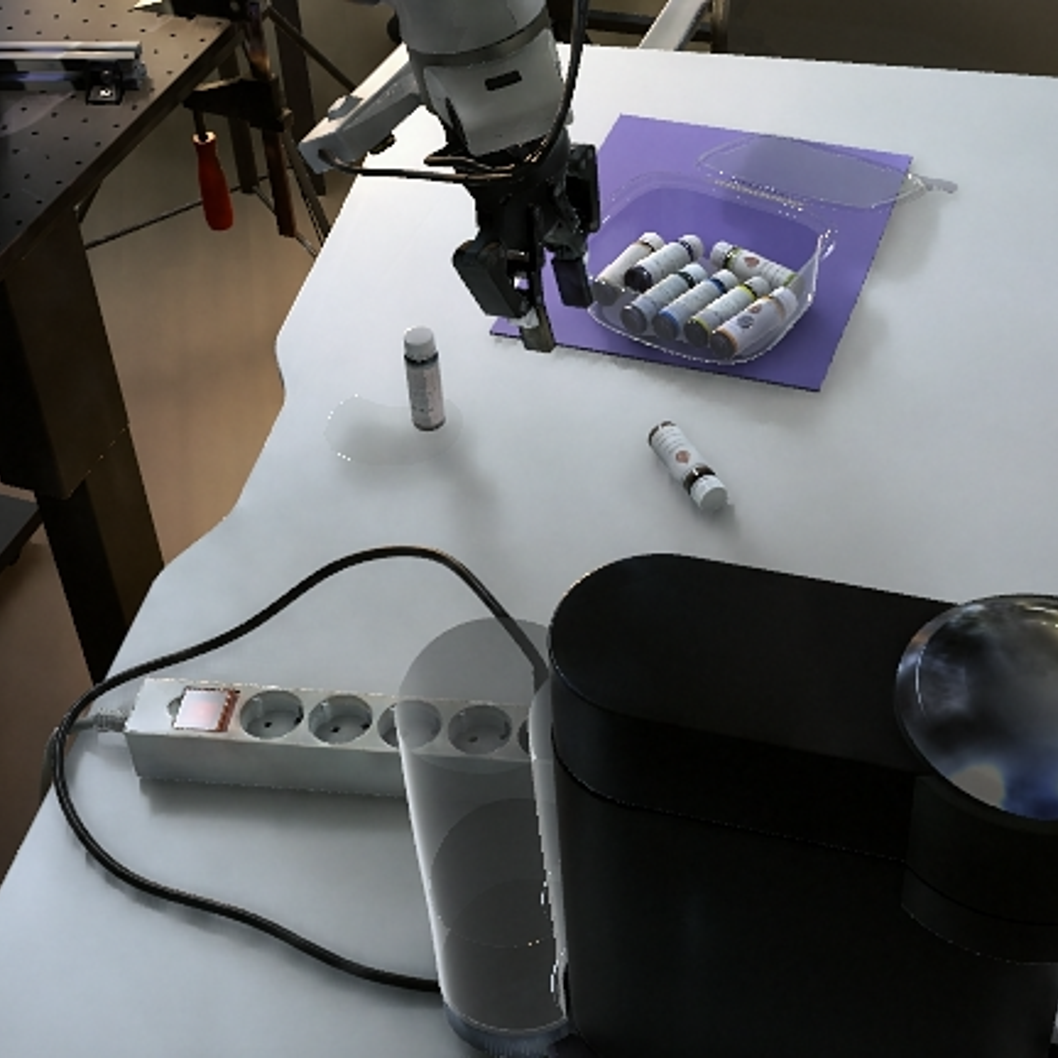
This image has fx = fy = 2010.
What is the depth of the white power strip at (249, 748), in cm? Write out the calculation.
Real size ≈ 6.0 cm
Opposite edges: (247, 786), (254, 685)
Size in the image = √((254 − 247)² + (786 − 685)²) = 101 px
Depth = focal length × real size / size in the image = 2010 × 6.0 / 101 = 119.4 cm
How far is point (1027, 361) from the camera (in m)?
1.49
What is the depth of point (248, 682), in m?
1.27
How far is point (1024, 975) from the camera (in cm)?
90.7
